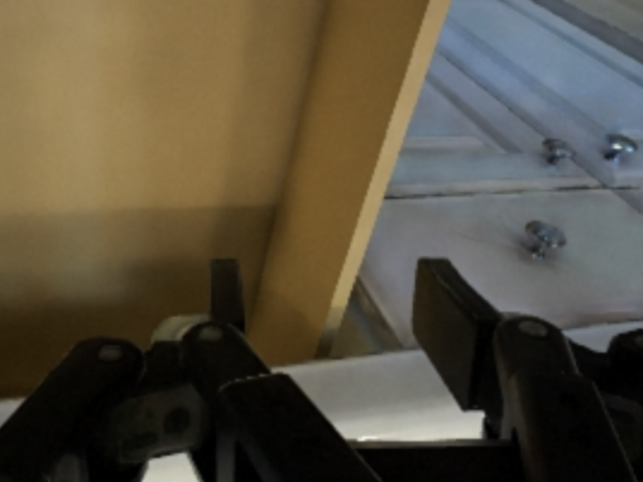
Operator: How far is the counter door @ (x=627, y=118) from me, looking through this camera? Give it in centimeters. A rough figure will do. Format: JSON
Robot: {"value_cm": 81}
Operator: Can you tell how far the surface at (x=332, y=92) is from the camera? Give it in centimeters. A rough figure will do. Format: JSON
Robot: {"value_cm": 39}
Operator: Estimate how far from the lens the surface at (x=560, y=159) is. Give it in centimeters. A rough figure will do. Format: JSON
Robot: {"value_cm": 68}
